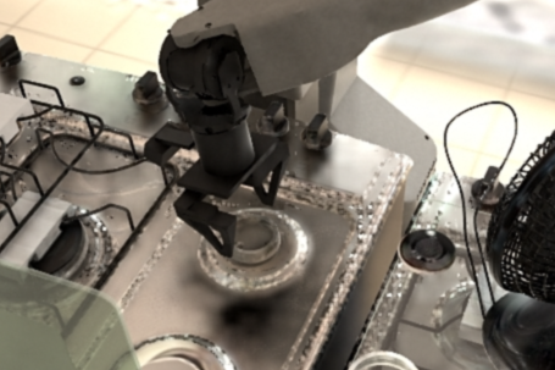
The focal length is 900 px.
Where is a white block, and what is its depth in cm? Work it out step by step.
Position in the image: (29, 238)
Edges: (25, 222), (51, 243)
Span in the image = √((51 - 25)² + (243 - 222)²) = 33 px
Physical span ≈ 3.7 cm
Distance = focal length × physical span / span in the image = 900 × 3.7 / 33 = 100.9 cm
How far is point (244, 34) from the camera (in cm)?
82.9
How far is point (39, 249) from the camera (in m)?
0.992
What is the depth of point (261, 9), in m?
0.830
